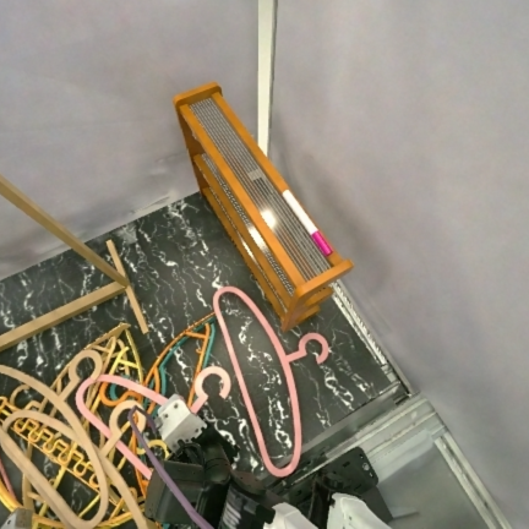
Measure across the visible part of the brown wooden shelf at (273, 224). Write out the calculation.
Real size ~ 48.9 cm
Edge pixels: (193, 89), (320, 302)
Size in the image = sqrt((320 - 193)**2 + (302 - 89)**2) = 248 px
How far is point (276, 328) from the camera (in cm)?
73.1
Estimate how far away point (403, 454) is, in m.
0.634
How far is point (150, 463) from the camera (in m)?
0.620
